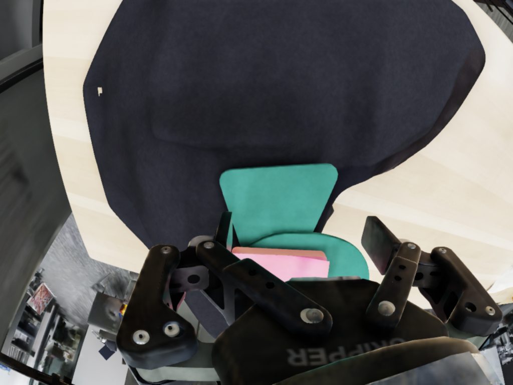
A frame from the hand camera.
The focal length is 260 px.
State the lateral offset of pixel (268, 11) with respect to the gripper tips. Answer in a sentence. To be in line with pixel (268, 11), the fingertips should slide 0.8 in left.
Would you say pixel (67, 119) is left or right of the gripper? Answer in a sentence. The side of the gripper that pixel (67, 119) is on is the left.
Move the jaws to point at pixel (122, 163): how far each way? Answer in a sentence. For the TCP to aim directly at pixel (122, 163), the required in-plane correction is 6.2 in left and 0.9 in up.
